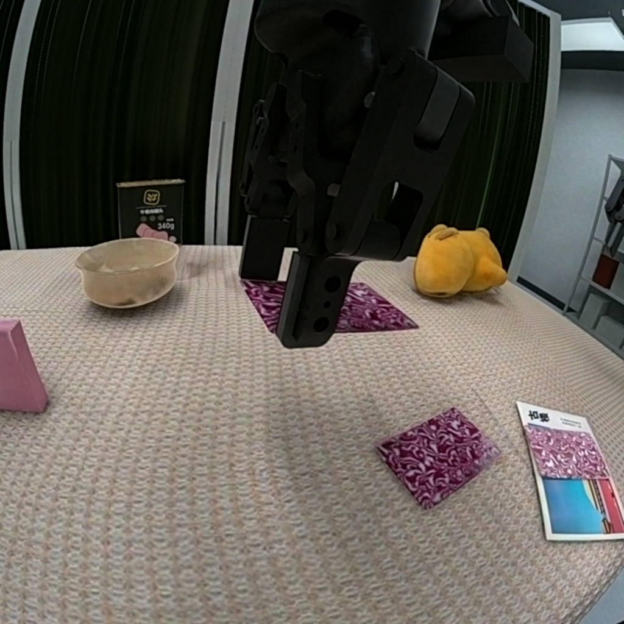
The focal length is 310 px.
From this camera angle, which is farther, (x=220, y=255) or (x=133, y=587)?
(x=220, y=255)

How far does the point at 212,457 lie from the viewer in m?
0.16

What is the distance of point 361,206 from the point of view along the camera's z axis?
0.07 meters

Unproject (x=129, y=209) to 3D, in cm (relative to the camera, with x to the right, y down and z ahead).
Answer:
(-28.5, -15.9, 41.3)

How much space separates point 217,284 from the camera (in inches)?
14.85

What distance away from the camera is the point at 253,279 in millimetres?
169

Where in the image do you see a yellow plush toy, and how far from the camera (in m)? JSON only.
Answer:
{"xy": [458, 262], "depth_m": 0.392}

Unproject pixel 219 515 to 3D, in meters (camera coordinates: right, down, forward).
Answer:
(-0.047, 0.104, 0.131)

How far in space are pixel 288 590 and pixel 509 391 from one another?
10.17 inches

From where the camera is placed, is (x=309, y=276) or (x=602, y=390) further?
(x=602, y=390)

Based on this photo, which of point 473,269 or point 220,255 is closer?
point 473,269

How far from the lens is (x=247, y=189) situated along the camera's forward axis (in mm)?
162

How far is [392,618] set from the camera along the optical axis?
8.9 centimetres

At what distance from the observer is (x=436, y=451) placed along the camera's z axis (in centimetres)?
18.6

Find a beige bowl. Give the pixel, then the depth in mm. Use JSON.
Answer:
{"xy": [114, 265], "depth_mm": 330}

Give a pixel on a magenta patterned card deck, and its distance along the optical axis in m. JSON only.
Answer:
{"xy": [444, 446], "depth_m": 0.190}

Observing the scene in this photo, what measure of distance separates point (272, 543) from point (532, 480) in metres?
0.18

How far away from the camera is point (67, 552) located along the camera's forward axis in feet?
0.28

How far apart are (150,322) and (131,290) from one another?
0.04 m

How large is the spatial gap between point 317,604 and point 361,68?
205mm
